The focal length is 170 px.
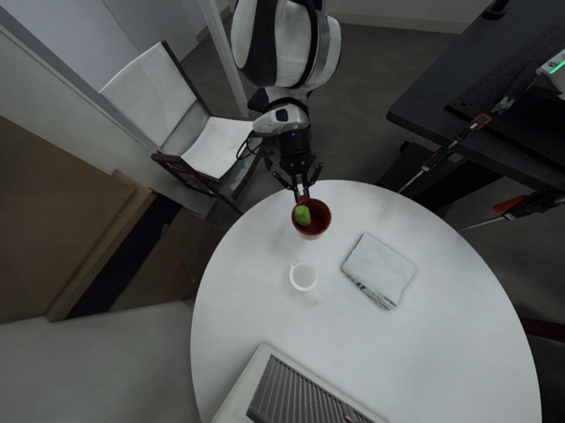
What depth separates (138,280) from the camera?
81.4 centimetres

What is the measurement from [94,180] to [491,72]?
1244 millimetres

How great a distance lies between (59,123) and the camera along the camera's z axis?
1.944ft

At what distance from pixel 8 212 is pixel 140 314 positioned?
0.66m

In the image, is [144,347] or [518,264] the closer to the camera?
[144,347]

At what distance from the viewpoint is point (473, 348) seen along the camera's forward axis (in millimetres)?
429

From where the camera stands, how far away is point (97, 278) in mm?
656

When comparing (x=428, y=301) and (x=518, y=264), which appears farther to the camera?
(x=518, y=264)

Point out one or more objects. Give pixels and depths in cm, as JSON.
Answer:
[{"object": "white folded towel", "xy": [383, 270], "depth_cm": 50.2}, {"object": "green bottle", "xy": [305, 216], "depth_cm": 35.6}, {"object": "clamp", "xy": [515, 211], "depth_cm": 39.5}, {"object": "clear measuring cup", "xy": [309, 276], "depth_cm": 53.3}, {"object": "chair", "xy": [174, 86], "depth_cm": 89.4}]

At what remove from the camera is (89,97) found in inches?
25.12

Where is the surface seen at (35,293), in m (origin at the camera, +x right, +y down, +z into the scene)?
(-0.815, 0.272, 0.553)

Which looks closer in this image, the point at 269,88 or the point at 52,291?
the point at 269,88

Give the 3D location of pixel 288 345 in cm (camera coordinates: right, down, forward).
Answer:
(1.6, 38.2, 47.6)

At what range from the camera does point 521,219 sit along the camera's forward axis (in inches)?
46.92

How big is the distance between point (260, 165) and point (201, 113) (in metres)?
0.65

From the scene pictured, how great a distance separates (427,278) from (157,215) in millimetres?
1053

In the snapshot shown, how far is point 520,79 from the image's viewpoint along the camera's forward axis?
402 mm

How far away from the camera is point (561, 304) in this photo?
1.00m
